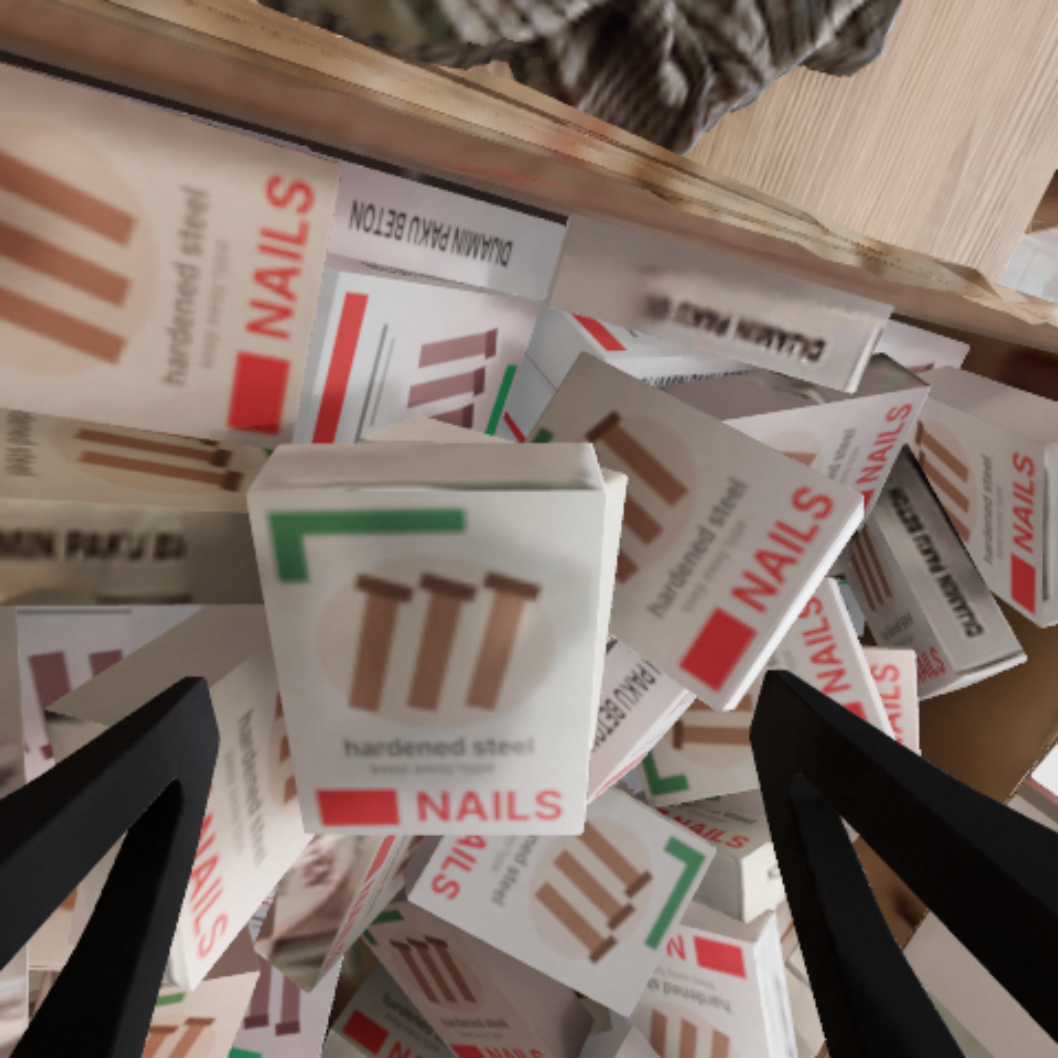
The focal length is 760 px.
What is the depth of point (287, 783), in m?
0.19
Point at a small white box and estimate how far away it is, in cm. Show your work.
Position in the image: (382, 602)
Opposite edges: (271, 639), (597, 639)
Span in the image = 597 - 271 = 326 px
Real span ≈ 6.7 cm
Depth = focal length * real span / span in the image = 760 * 6.7 / 326 = 15.6 cm
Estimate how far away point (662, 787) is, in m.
0.30
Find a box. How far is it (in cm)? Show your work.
Position in the image: (82, 208)
Opposite edges: (19, 409), (79, 84)
Span in the image = sqrt((79 - 19)^2 + (409 - 84)^2) = 330 px
Real span ≈ 6.7 cm
Depth = focal length * real span / span in the image = 760 * 6.7 / 330 = 15.4 cm
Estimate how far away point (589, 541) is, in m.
0.15
